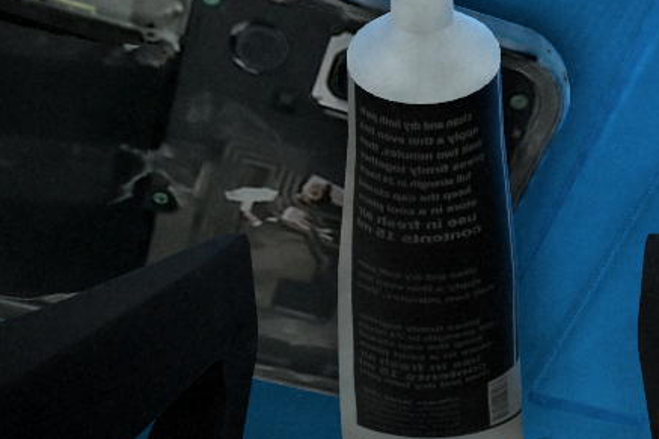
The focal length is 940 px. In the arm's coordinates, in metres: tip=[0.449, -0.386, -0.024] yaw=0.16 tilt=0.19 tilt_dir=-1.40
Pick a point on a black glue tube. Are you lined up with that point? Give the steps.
Black glue tube: pixel (451, 313)
Where the gripper would land: (448, 190)
Error right in the image ≈ 0.000 m
Error up in the image ≈ -0.023 m
Image right, in the arm's axes = (cos(yaw), sin(yaw)) = (cos(0.16), sin(0.16)) = (0.987, 0.159)
Image up, in the arm's axes = (-sin(yaw), cos(yaw)) = (-0.159, 0.987)
Move = error right × image right + error up × image up = 0.000 × (0.987, 0.159) + (-0.023) × (-0.159, 0.987) = (0.004, -0.023) m
Target = tip + move = (0.449, -0.386) + (0.004, -0.023) = (0.453, -0.409) m
Distance to move = √(0.004² + (-0.023)²) = 0.023 m
Lined up (within 0.02 m)? 0.023 ≥ 0.02, so no
